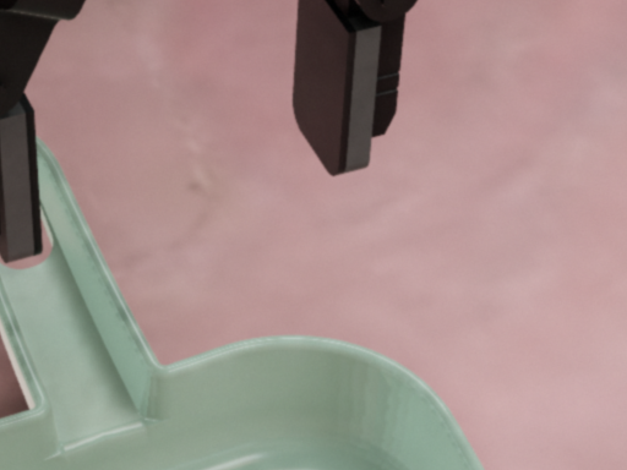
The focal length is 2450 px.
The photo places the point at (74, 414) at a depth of 552 millimeters.
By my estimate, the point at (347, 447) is 567 millimeters from the camera.
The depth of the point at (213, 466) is 563 millimeters.
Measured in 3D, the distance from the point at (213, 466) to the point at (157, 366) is 32 millimeters.
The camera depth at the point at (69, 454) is 547 millimeters.
